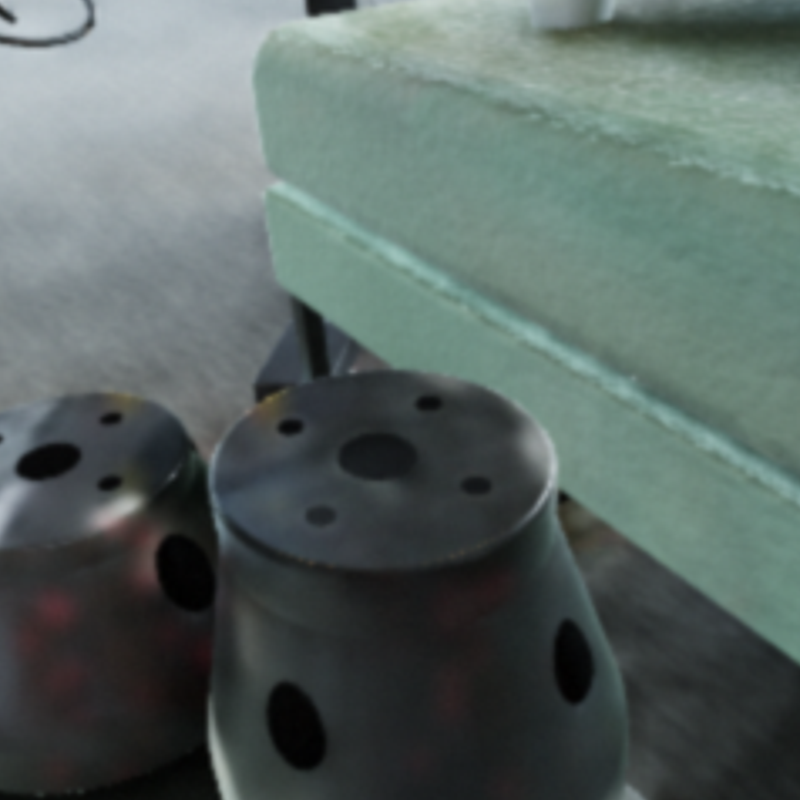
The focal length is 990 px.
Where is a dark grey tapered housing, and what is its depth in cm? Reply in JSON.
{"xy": [85, 576], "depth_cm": 18.6}
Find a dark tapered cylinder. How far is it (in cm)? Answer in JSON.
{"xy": [415, 529], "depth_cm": 14.0}
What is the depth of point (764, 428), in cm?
29.8
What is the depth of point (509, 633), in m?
0.145
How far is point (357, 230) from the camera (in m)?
0.496
